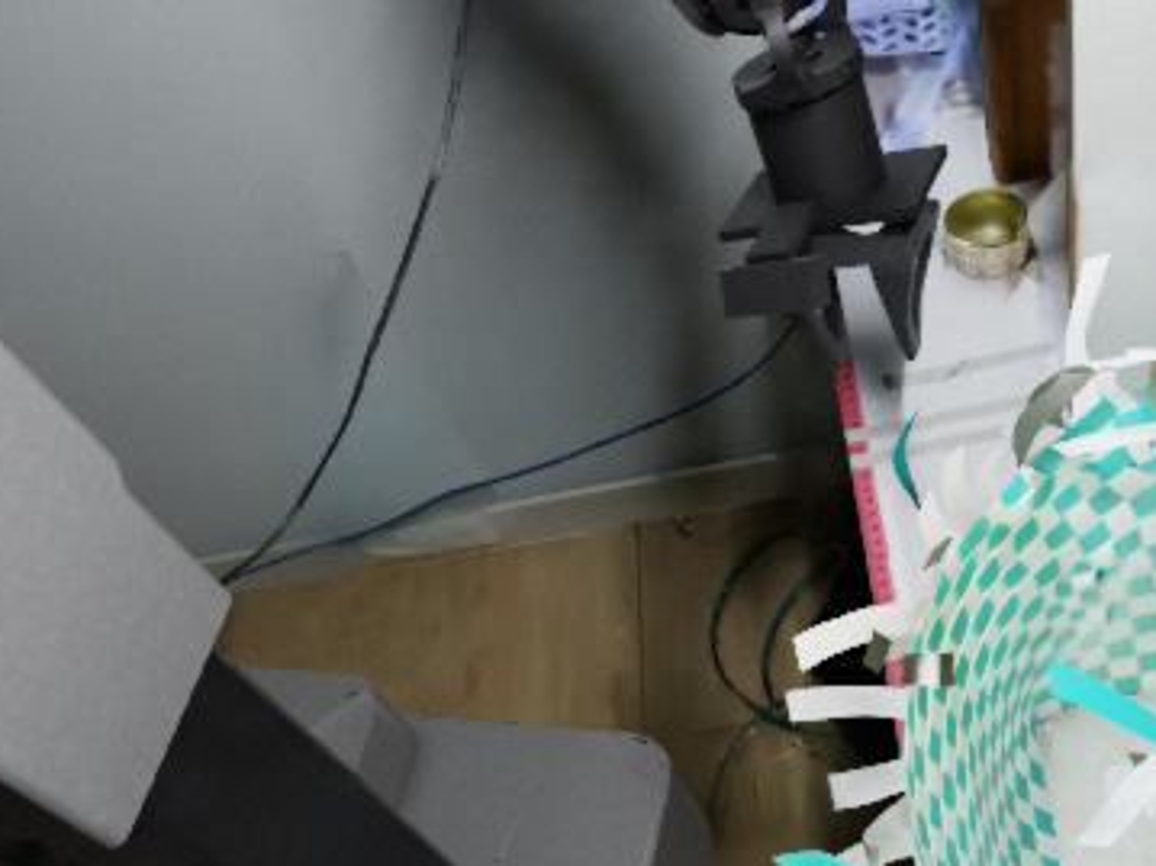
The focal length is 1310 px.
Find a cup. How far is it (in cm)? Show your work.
Location: (986, 210)
Opposite edges: (985, 186), (985, 280)
Apparent size = 280 - 186 = 94 px
Physical size ≈ 6.5 cm
Depth = focal length * physical size / apparent size = 1310 * 6.5 / 94 = 90.6 cm
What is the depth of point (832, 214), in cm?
62.4
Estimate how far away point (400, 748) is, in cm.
132.0
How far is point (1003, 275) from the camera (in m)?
0.849
